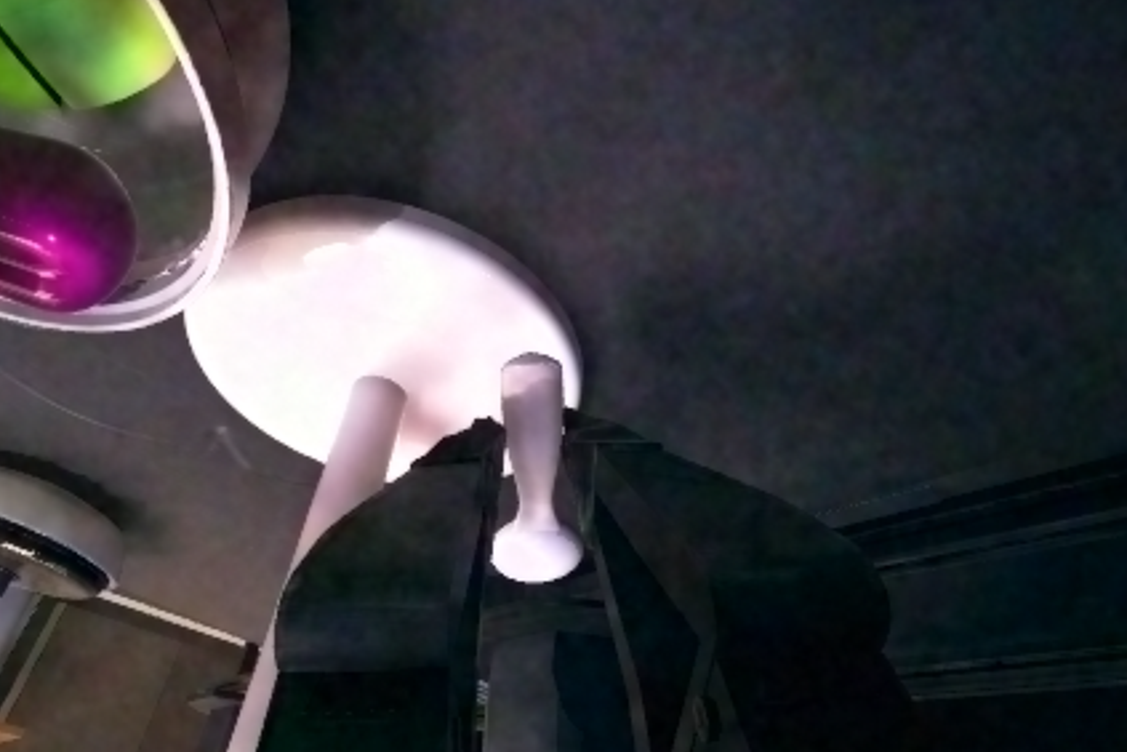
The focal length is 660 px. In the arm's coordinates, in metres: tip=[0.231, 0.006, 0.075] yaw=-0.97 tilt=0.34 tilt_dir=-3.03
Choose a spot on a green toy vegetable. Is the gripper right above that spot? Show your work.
Green toy vegetable: at (11, 81)
Spot straight below the gripper: (557, 246)
Error right in the picture ≈ -0.110 m
Error up in the picture ≈ 0.059 m
Picture right, in the arm's axes = (cos(yaw), sin(yaw)) = (cos(-0.97), sin(-0.97)) = (0.565, -0.825)
Picture up, in the arm's axes = (-sin(yaw), cos(yaw)) = (0.825, 0.565)
Move = error right * picture right + error up * picture up = -0.110 * (0.565, -0.825) + 0.059 * (0.825, 0.565) = (-0.013, 0.124) m
Goal = tip + move = (0.231, 0.006) + (-0.013, 0.124) = (0.218, 0.130) m
Distance to move = sqrt((-0.013)^2 + 0.124^2) = 0.125 m
Lined up (within 0.02 m)? 0.125 >= 0.02, so no
